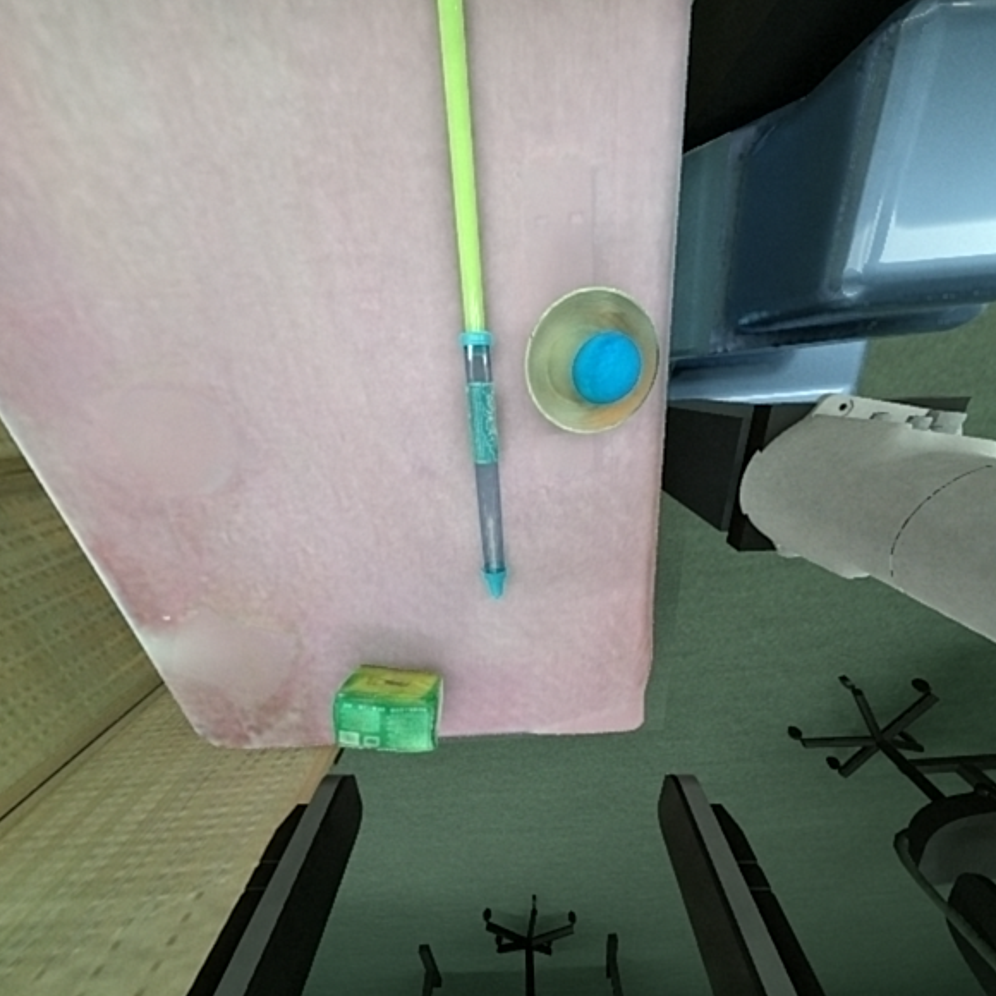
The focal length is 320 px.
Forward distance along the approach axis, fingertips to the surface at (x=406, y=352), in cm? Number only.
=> 29.2
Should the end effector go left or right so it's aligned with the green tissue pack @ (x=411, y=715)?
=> left
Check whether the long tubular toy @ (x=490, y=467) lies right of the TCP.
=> no
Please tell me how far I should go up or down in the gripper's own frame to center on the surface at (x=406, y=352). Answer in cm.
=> up by 13.7
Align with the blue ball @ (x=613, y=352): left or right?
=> right
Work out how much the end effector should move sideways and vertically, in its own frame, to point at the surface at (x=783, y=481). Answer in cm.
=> right by 26.6, then up by 1.7
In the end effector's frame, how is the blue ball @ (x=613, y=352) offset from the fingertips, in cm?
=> right by 8.3, then up by 13.2, then forward by 23.0
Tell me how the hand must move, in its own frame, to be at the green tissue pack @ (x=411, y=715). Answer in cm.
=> left by 13.6, then down by 30.0, then forward by 23.3
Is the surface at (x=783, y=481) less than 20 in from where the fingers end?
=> yes
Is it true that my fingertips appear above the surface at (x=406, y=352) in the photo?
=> no
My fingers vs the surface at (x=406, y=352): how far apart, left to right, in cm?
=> left by 11.0
